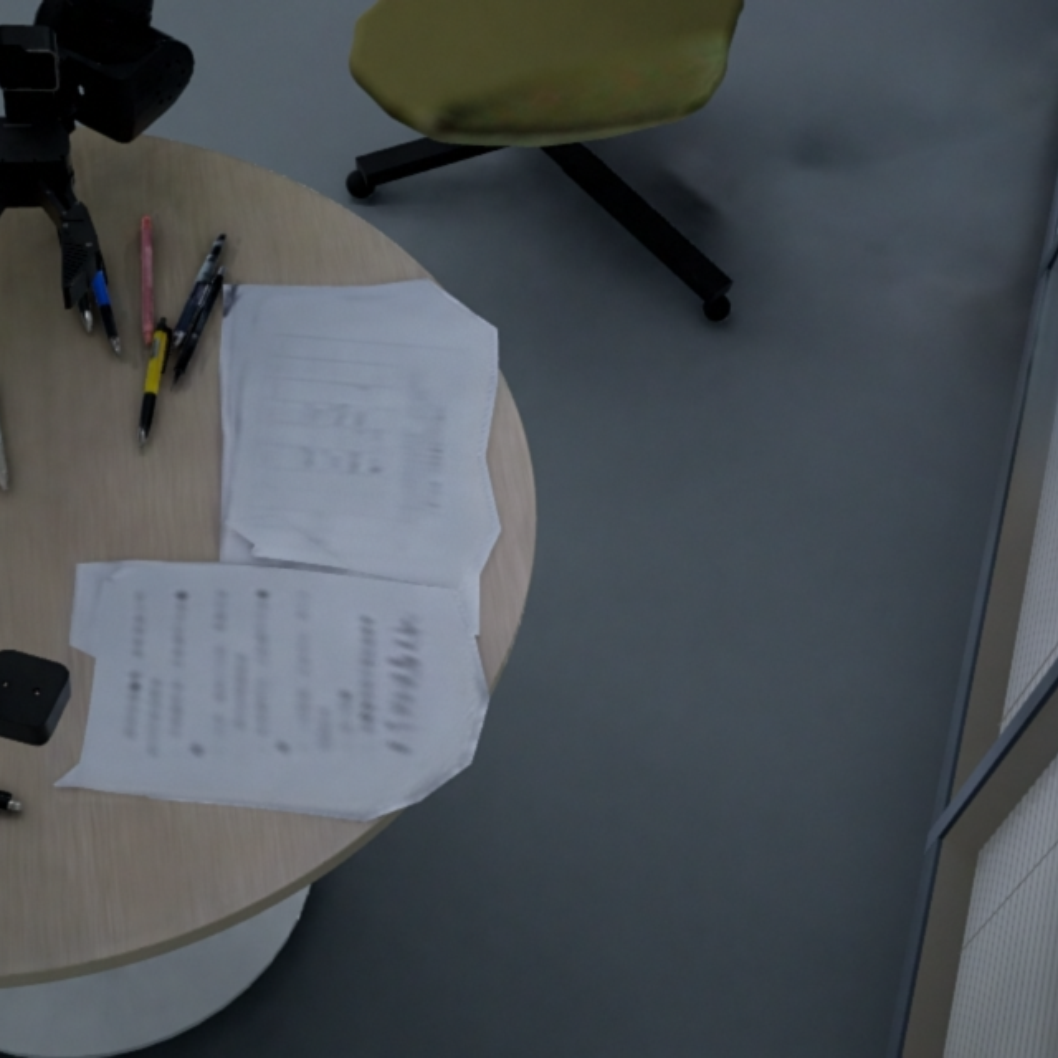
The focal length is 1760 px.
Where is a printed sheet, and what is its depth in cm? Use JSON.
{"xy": [238, 706], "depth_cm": 140.7}
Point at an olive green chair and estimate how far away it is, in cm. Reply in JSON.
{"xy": [516, 71], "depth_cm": 231.1}
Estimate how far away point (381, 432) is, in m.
1.59
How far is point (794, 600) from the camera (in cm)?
251.4
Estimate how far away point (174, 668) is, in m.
1.41
